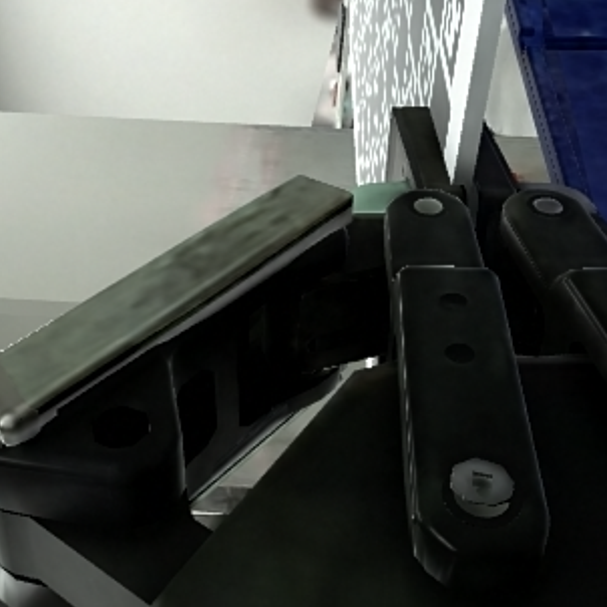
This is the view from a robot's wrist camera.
Is it the case that the surface at 537,248 is closer to the camera than the surface at 41,322? Answer yes or no.
yes
What's the spatial distance between the surface at 41,322 and the surface at 537,248?
Close to 1.971 m.
The surface at 115,256 or the surface at 370,286: which one is farther away from the camera?
I'd go with the surface at 115,256.
Quick one: the surface at 95,314 or the surface at 348,591, which is farther out from the camera?
My answer is the surface at 95,314.
Along the viewing direction, how far away is the surface at 115,358?
Roughly 0.093 m.
How far apart, point to point, are the surface at 115,358 and the surface at 115,256?
It comes to 2.024 m.
